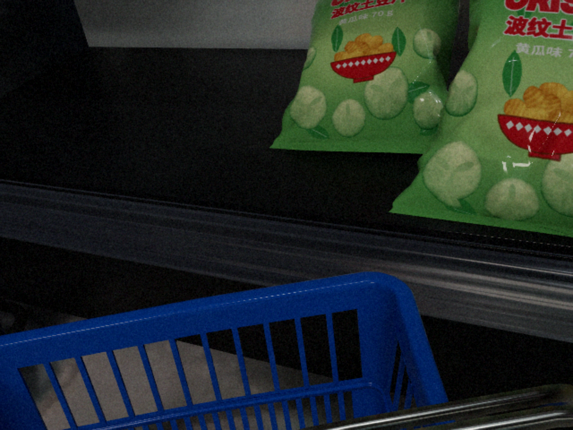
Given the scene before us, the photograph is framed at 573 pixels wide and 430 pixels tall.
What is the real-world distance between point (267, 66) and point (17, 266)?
35.1cm

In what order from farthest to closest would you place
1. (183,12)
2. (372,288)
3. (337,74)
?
(183,12)
(337,74)
(372,288)

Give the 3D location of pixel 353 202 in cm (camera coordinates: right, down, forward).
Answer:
(4.6, -0.9, 42.6)

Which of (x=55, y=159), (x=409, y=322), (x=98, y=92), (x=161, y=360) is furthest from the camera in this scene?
(x=98, y=92)

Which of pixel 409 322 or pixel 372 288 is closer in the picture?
pixel 409 322

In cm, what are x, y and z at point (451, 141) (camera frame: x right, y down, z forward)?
(10.6, -4.7, 39.2)

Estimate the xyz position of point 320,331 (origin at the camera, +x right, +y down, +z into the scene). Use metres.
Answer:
(0.030, 0.101, 0.529)

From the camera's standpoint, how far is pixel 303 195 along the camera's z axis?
17.37 inches

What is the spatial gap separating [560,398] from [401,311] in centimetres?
21.1

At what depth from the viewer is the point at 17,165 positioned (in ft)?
1.80

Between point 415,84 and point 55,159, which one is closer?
point 415,84

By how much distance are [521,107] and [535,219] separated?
0.226ft

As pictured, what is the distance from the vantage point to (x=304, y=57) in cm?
67.4

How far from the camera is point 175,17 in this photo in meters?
0.74

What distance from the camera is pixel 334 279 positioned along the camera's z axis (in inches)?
14.95

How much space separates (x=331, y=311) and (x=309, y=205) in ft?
0.27

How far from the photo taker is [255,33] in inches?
28.05

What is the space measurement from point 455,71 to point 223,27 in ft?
0.94

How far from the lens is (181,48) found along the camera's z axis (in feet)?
2.50

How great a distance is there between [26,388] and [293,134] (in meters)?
0.27

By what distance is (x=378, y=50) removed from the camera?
18.28 inches

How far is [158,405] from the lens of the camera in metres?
0.40

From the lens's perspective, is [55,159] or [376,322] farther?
[55,159]
